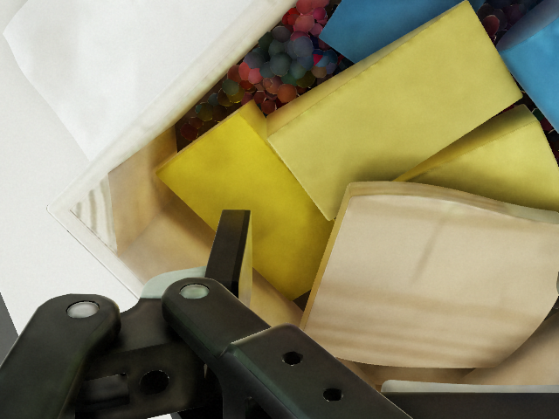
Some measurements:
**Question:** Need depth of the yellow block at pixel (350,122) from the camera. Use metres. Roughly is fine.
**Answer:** The camera is 0.17 m from the yellow block at pixel (350,122).

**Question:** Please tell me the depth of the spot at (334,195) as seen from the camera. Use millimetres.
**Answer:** Depth: 176 mm.

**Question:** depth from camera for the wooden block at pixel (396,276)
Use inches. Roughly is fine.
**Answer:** Looks like 7 in.

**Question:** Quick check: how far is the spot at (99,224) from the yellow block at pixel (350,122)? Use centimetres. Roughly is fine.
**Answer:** About 7 cm apart.

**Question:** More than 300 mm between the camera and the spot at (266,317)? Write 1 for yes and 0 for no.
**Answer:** 0

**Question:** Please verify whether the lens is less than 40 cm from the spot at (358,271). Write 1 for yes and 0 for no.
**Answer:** 1

